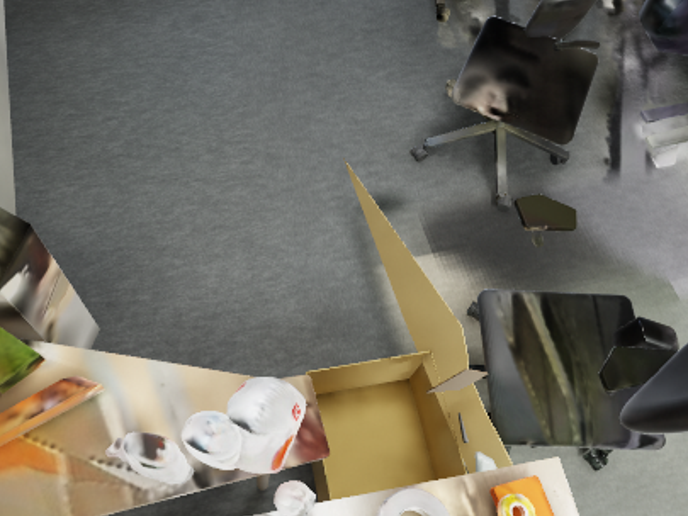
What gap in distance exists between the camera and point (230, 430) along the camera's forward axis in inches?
49.94

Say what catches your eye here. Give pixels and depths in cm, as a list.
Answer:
- chair (573,352): 197.5 cm
- yellow tape roll (503,508): 126.7 cm
- orange case (532,484): 131.8 cm

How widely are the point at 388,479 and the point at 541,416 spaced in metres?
0.589

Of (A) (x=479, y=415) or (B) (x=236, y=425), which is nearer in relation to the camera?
(B) (x=236, y=425)

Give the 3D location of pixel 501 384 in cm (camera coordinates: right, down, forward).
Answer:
(44.4, 35.7, 190.6)

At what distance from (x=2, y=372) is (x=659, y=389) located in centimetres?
150.0

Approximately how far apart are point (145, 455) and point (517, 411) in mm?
1082

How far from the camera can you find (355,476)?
219.1 cm

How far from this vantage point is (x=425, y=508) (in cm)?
125.4

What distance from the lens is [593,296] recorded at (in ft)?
6.773

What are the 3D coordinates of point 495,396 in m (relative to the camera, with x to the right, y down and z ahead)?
(0.423, 0.390, 1.901)

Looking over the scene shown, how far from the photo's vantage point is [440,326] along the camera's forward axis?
2.024 meters

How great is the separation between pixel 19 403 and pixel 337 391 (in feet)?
3.961

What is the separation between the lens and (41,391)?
1296 mm

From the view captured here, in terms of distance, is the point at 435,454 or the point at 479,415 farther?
the point at 435,454

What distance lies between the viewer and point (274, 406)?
129.3 centimetres

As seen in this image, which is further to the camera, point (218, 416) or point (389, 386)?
point (389, 386)

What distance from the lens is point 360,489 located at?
217.5cm
